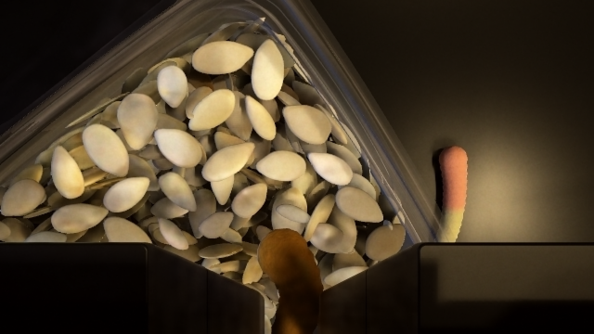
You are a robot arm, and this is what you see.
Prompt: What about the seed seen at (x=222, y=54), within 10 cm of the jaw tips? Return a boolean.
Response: true

